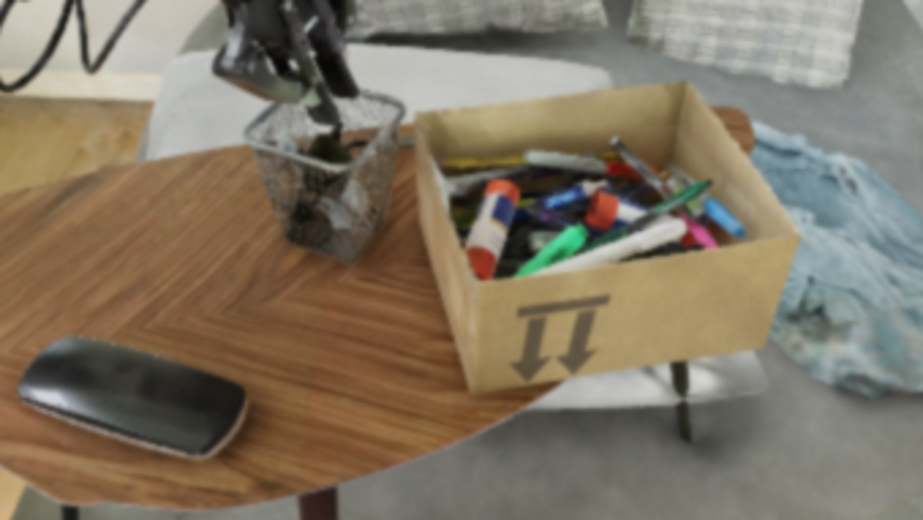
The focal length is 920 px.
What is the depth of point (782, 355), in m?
1.332
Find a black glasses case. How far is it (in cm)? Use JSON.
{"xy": [132, 396], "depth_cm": 62.0}
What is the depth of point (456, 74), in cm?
137.9
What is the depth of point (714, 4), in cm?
184.5
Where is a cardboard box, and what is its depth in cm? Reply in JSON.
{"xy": [695, 284], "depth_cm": 62.7}
